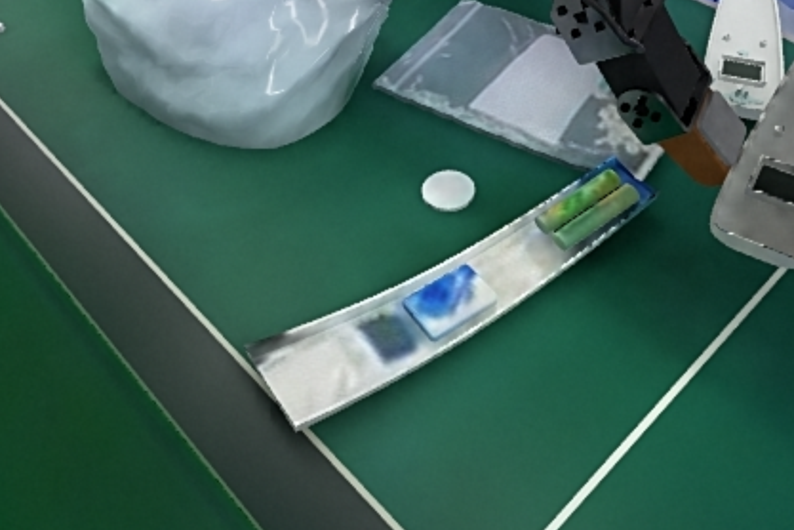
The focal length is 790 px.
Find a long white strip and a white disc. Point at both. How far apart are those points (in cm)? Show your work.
Long white strip: pixel (598, 206), depth ≈ 35.4 cm
White disc: pixel (440, 189), depth ≈ 38.3 cm
Difference in the image plane ≈ 7.1 cm
Depth difference = 38.3 - 35.4 = 2.9 cm
Total distance = √(difference in the image plane² + depth difference²) = √(7.1² + 2.9²) = 7.7 cm
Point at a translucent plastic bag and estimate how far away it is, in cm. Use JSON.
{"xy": [221, 48], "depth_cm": 39.1}
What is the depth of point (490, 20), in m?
0.477
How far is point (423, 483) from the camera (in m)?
0.284
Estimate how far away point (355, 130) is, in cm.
41.9
